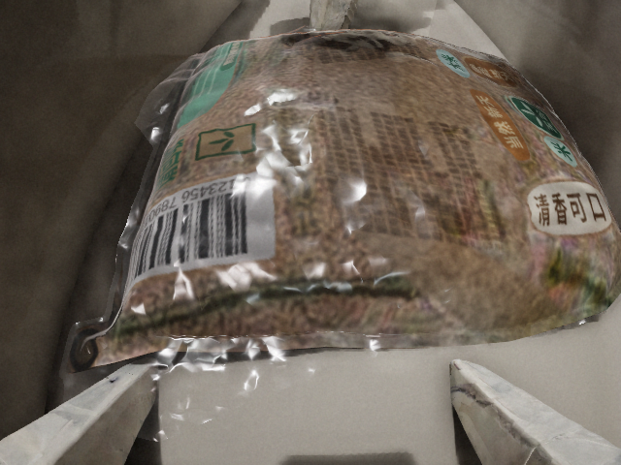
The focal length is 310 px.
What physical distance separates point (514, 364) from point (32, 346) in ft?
0.58

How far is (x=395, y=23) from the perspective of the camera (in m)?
0.23

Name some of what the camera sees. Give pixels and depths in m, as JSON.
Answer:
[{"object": "brown food bag", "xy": [320, 215], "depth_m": 0.095}]

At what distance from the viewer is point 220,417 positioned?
84mm

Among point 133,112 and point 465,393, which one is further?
point 133,112

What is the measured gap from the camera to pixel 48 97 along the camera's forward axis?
7.8 cm

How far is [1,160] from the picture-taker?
2.46 inches

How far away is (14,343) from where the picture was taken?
2.67 inches

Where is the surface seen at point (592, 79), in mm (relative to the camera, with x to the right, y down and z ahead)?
(173, -94, 120)

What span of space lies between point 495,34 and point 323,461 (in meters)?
0.35

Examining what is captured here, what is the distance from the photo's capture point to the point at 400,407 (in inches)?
3.39

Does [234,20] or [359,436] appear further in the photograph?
[234,20]

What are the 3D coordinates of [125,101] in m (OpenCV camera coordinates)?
(-0.093, -0.066, 0.128)

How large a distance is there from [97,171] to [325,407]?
13.3cm

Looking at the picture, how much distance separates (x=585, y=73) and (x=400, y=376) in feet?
0.69

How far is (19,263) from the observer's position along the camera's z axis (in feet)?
0.24

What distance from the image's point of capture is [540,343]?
9.4cm

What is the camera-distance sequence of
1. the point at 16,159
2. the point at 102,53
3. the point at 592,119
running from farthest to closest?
the point at 592,119, the point at 102,53, the point at 16,159
